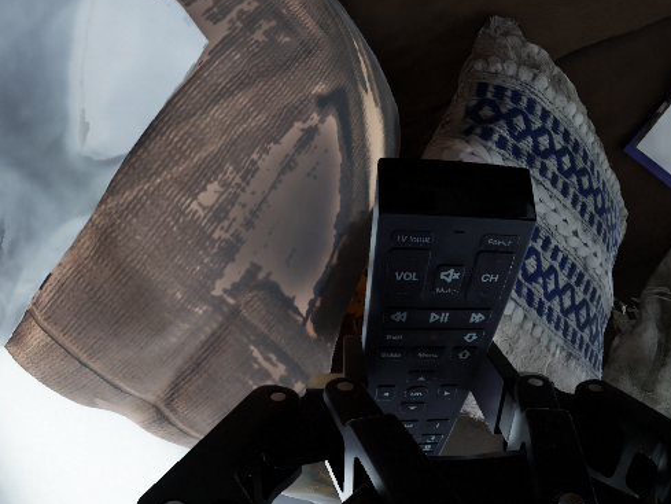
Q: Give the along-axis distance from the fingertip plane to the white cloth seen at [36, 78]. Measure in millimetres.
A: 64 millimeters
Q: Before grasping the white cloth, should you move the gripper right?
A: No
